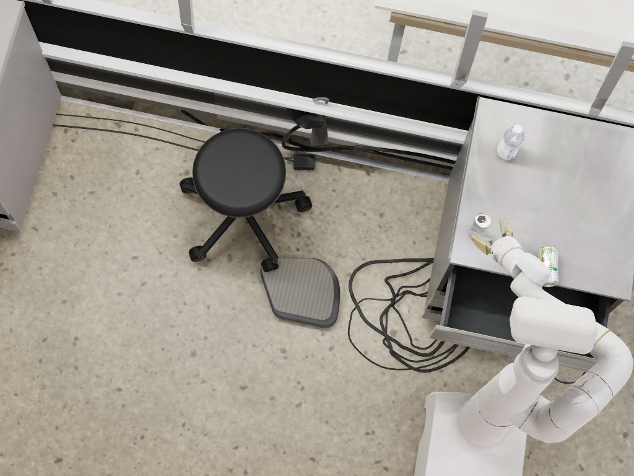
**Point column 459, row 235 and point column 537, row 300: which one is nearer to the camera?**
point column 537, row 300

**How far would I have to move to get from the clear plastic water bottle located at column 512, row 141 to point column 509, row 116 in a straight line (feet)?**
0.7 feet

**Of point column 486, row 454 and point column 546, row 293, which has the smaller depth?**
point column 546, row 293

**Which of the two, point column 104, row 157 or the clear plastic water bottle located at column 512, row 141, is further from the camera?**
point column 104, row 157

**Need depth of point column 509, row 116 from the camera. In feet, please.**
12.8 feet

**Would point column 605, row 217 be more than 20 feet from the camera in this shot?**
no

